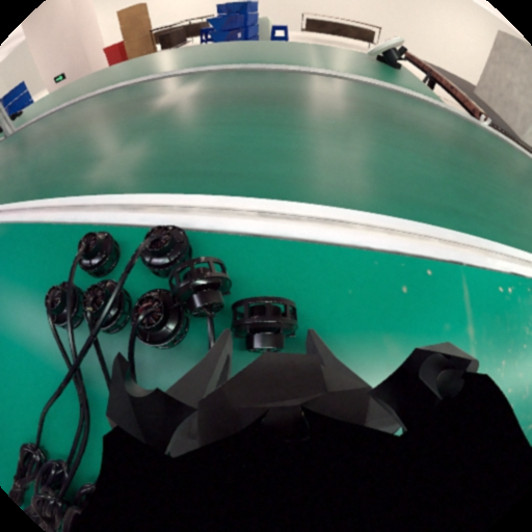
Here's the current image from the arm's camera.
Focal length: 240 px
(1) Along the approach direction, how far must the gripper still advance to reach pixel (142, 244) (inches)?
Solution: 1.0
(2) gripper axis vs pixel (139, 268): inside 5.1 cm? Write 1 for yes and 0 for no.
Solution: 0
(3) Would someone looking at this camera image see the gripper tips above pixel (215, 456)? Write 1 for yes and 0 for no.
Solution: 1
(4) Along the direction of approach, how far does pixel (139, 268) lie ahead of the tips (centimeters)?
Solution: 4.9
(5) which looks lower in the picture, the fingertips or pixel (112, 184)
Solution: the fingertips
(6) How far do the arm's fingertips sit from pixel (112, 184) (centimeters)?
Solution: 24.2
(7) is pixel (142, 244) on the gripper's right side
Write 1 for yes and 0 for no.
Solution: 0
